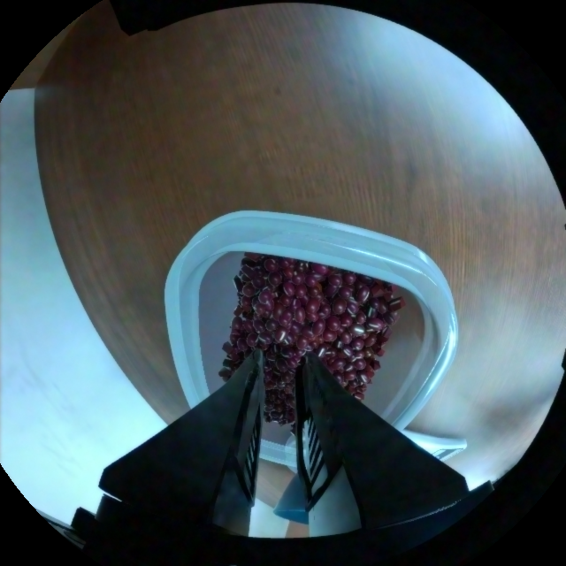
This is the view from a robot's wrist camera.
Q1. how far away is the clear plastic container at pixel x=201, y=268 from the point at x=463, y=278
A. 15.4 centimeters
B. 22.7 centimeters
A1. A

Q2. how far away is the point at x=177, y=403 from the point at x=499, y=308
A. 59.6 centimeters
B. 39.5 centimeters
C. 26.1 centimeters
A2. B

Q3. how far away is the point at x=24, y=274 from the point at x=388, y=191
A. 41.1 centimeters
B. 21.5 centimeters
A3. A

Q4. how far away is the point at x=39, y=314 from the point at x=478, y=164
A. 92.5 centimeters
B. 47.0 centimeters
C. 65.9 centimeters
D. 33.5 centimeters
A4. B

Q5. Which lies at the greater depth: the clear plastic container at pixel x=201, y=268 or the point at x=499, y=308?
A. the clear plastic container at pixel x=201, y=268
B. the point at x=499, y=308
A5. B

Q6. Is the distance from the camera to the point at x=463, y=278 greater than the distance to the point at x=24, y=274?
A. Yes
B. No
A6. B

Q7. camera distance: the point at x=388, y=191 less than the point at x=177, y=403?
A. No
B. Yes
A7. B

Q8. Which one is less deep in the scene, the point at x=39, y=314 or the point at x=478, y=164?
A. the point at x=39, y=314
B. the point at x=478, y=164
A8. B

